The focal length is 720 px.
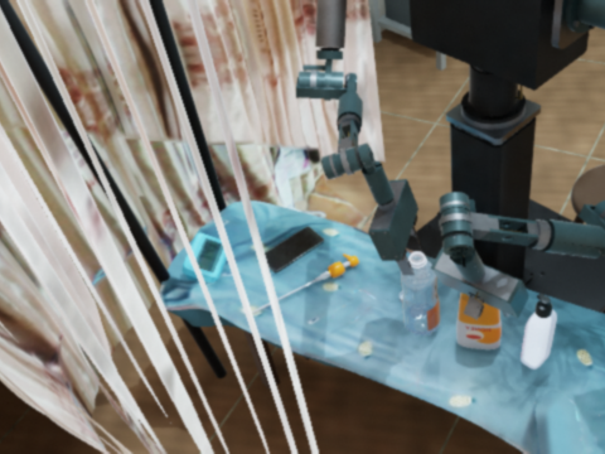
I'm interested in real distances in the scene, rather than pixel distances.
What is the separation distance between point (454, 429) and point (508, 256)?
51.3 cm

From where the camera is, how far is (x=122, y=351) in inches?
93.40

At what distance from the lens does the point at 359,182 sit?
109.00 inches

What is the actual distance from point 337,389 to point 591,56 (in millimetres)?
1896

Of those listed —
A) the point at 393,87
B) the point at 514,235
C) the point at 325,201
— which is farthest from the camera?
the point at 393,87

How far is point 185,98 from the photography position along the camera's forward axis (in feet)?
6.052

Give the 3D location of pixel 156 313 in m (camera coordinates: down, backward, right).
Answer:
(0.296, -2.465, -0.498)

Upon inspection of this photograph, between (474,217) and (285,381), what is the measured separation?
120.4 cm

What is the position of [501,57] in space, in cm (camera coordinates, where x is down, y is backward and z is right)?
(-32.2, -138.6, 37.7)

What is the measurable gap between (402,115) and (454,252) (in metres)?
1.965

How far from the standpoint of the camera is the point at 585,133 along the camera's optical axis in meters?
2.759

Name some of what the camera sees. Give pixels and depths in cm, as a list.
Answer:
- large clear plastic bottle [415, 285]: 155.0 cm
- black smartphone [294, 250]: 193.0 cm

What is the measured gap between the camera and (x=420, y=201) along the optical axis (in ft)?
8.673

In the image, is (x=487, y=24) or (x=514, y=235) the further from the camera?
(x=487, y=24)

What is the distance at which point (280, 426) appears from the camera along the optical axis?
2085mm

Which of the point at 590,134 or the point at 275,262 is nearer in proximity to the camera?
the point at 275,262

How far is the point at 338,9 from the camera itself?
1.592 metres

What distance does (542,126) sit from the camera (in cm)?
282.4
